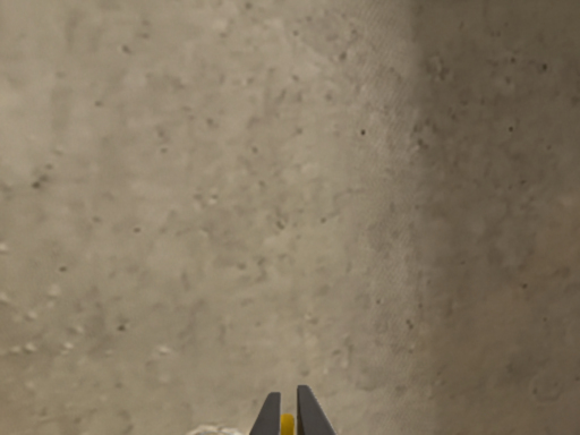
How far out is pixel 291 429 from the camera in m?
0.09

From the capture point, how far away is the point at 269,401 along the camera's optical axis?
0.319ft

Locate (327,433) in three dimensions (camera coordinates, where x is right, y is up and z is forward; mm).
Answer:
(8, -44, 77)

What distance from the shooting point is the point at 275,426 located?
0.278 feet

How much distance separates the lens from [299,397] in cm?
9.4

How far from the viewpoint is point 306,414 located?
0.280 ft

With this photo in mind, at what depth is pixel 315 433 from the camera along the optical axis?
7.7 cm

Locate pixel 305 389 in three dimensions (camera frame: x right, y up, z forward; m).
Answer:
(0.004, -0.044, 0.098)

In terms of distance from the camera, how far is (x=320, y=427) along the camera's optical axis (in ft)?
0.26

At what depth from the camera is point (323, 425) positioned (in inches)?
3.16

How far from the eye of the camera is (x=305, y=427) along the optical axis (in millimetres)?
79

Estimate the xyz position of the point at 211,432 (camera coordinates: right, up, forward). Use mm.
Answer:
(-36, -97, 172)

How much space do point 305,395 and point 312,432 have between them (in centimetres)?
1.7
